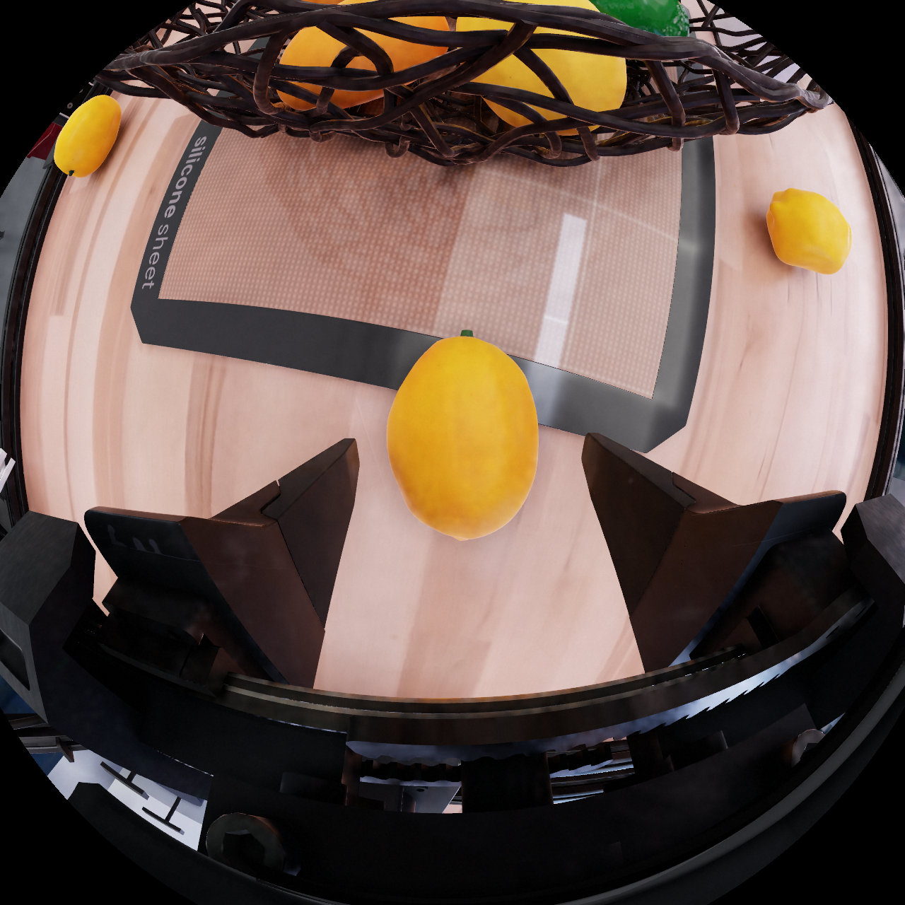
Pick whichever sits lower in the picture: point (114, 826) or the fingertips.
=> Point (114, 826).
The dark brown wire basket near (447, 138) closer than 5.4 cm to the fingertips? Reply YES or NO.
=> NO.
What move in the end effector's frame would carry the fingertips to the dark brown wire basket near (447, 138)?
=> 0.7 cm left, then 11.6 cm up, then 6.9 cm forward.
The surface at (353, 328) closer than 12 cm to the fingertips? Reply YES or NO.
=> YES.
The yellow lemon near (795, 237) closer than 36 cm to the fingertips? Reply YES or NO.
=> YES.
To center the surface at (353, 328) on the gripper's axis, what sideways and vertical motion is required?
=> 4.6 cm left, then 3.1 cm up.
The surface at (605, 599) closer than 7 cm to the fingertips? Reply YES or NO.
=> NO.
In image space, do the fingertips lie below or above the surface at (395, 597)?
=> Above.
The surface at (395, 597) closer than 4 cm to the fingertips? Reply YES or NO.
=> NO.
